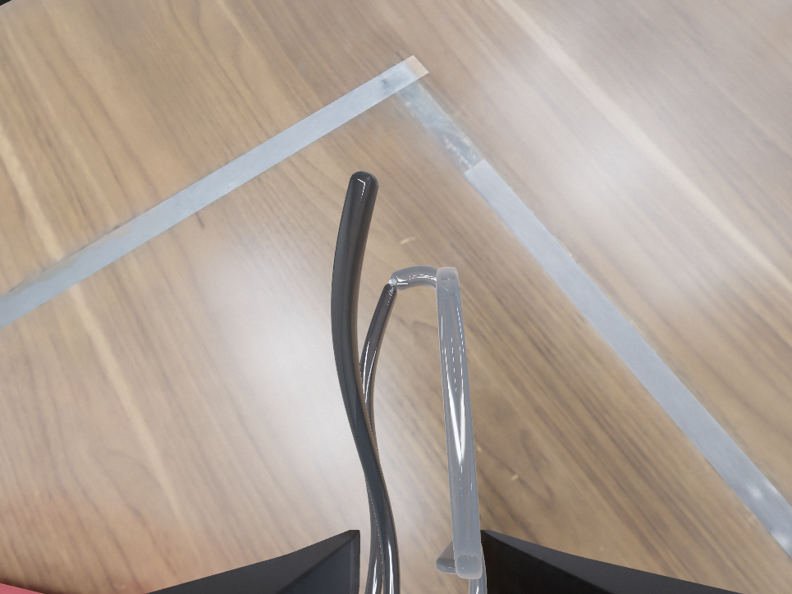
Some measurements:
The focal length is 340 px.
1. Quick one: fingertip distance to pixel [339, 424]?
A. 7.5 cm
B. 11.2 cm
B. 11.2 cm
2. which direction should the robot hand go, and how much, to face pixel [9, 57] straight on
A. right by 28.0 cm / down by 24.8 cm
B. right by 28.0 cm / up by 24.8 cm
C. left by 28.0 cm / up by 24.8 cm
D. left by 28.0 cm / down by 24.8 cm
C. left by 28.0 cm / up by 24.8 cm
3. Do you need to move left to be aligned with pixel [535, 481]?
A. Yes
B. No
B. No
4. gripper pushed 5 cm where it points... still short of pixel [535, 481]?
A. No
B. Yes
B. Yes
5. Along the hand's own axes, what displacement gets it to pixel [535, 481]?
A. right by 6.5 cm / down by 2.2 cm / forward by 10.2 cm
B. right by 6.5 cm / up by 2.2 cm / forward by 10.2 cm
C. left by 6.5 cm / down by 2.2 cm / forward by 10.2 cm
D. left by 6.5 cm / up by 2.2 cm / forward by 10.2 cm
A. right by 6.5 cm / down by 2.2 cm / forward by 10.2 cm
